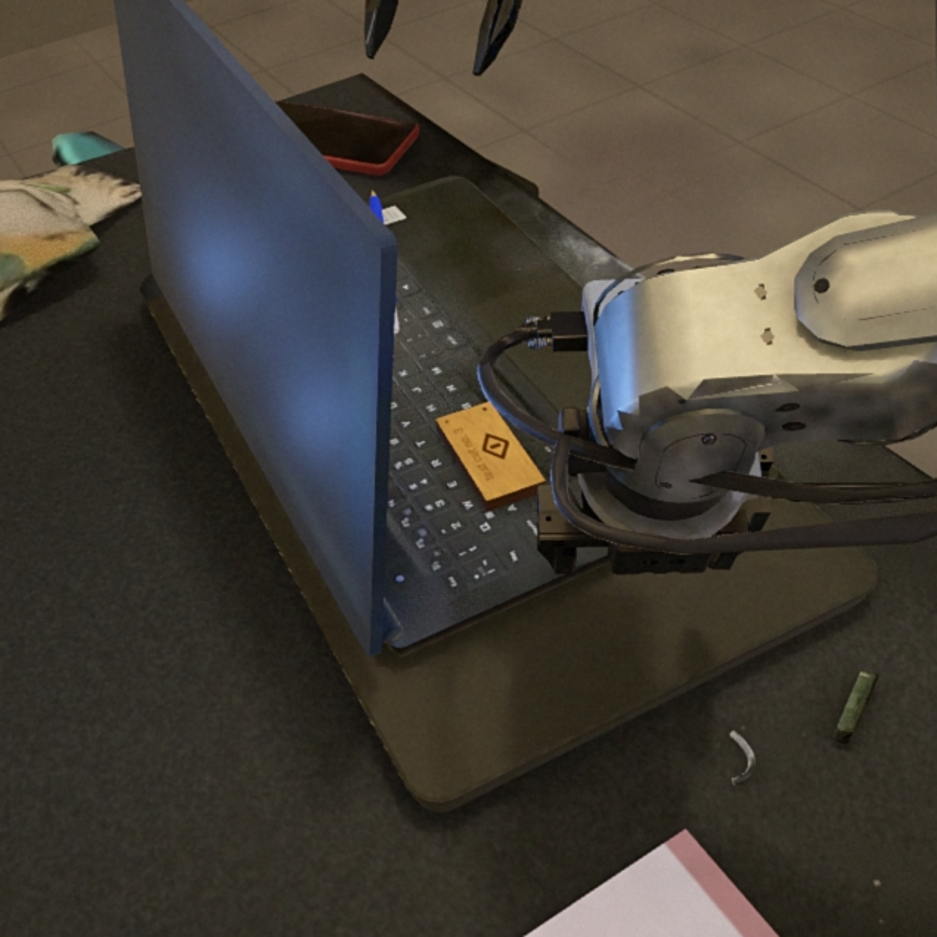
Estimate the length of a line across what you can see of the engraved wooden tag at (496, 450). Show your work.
True size ≈ 3.6 cm
Edges: (462, 472), (516, 438)
Size in the image = sqrt((516 - 462)^2 + (472 - 438)^2) = 64 px
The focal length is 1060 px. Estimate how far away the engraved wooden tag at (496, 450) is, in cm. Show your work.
Depth = focal length * true size / size in the image = 1060 * 3.6 / 64 = 59.6 cm
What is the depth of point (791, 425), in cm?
31.2
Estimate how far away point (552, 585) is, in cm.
52.2
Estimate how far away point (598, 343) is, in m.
0.329
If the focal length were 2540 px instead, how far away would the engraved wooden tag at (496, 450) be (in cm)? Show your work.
Depth = focal length * true size / size in the image = 2540 * 3.6 / 64 = 142.9 cm
